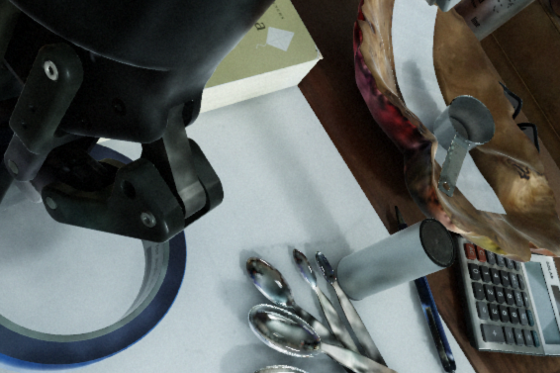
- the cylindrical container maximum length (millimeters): 85
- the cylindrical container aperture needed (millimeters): 31
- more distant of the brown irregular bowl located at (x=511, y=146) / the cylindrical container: brown irregular bowl
